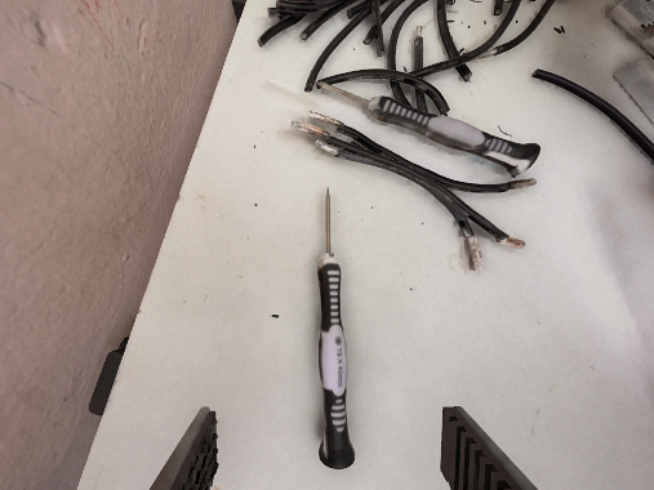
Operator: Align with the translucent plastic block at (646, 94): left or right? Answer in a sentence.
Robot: With respect to the fingers, the translucent plastic block at (646, 94) is located on the right.
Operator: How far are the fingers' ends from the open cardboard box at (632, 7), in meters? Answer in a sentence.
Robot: The gap from the gripper tips to the open cardboard box at (632, 7) is around 0.327 m.
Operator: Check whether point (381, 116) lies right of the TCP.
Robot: yes
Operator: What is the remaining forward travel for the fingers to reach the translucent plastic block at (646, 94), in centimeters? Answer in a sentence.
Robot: The remaining forward travel before the fingers are even with the translucent plastic block at (646, 94) is 8.6 cm.
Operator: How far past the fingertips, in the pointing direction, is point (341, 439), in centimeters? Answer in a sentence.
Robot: For the fingertips to be even with point (341, 439), the arm must advance 2.8 cm.
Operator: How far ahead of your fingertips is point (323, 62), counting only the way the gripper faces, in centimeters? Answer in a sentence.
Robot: Looking down the gripper's axis, the fingertips are behind point (323, 62) by 8.9 cm.
